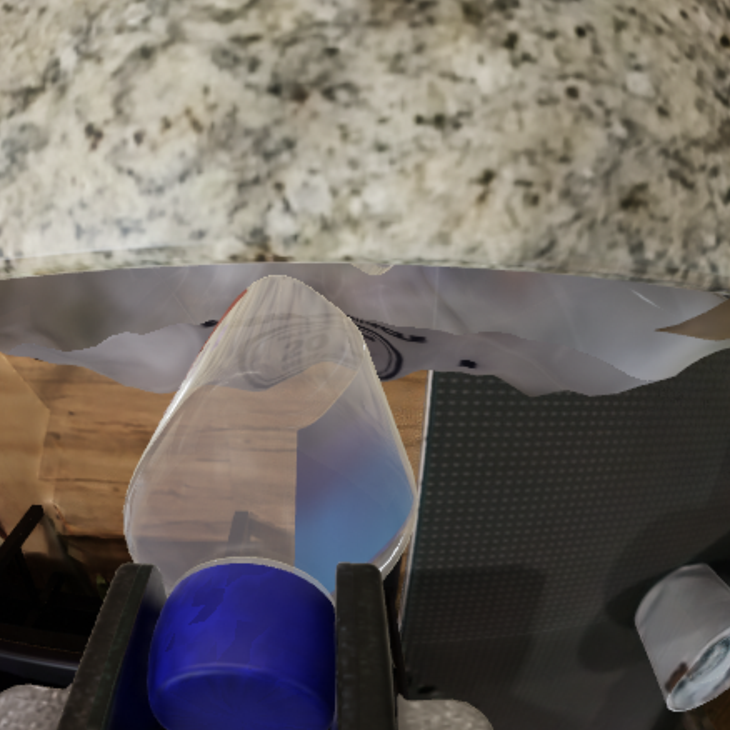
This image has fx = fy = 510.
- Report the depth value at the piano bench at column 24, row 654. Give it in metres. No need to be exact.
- 0.66 metres
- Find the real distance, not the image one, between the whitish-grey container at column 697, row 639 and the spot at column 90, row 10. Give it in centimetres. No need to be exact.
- 166 centimetres
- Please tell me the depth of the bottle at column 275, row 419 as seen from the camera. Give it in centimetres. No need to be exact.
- 9 centimetres
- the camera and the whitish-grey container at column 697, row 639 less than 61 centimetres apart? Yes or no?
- no
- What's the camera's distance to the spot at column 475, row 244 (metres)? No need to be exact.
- 0.14 metres
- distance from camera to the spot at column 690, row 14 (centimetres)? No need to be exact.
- 12 centimetres
